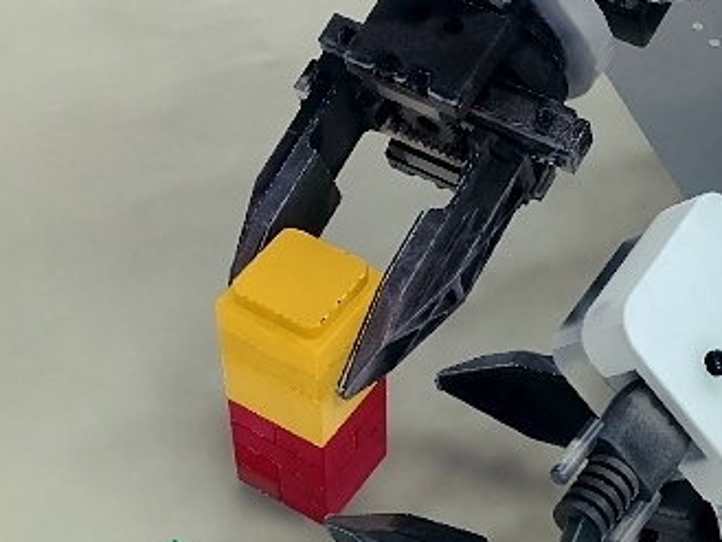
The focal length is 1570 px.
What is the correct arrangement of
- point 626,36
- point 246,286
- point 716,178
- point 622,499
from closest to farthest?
point 622,499 < point 246,286 < point 626,36 < point 716,178

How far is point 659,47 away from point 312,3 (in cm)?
124.8

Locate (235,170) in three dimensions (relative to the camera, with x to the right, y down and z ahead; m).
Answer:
(-0.043, -0.034, 0.542)

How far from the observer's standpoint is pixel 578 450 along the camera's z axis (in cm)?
29.8

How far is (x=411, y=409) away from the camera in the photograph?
471mm

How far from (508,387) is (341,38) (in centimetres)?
10.4

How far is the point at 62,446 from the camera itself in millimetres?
463

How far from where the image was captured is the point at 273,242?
40.5cm

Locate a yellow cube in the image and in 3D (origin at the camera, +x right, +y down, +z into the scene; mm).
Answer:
[268,360], at (-23, 23, 400)

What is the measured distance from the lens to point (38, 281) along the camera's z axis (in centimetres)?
50.8

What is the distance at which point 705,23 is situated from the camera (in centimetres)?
181.8

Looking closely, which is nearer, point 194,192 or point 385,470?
point 385,470

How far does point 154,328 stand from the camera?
494 millimetres

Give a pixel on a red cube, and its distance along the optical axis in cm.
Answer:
[314, 481], 42.7 cm

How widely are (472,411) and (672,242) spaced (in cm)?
16.4

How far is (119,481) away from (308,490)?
0.195 ft

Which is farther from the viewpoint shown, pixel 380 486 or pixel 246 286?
pixel 380 486

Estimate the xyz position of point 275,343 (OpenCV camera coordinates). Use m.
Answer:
(-0.021, 0.018, 0.393)

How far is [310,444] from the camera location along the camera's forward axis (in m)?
0.416
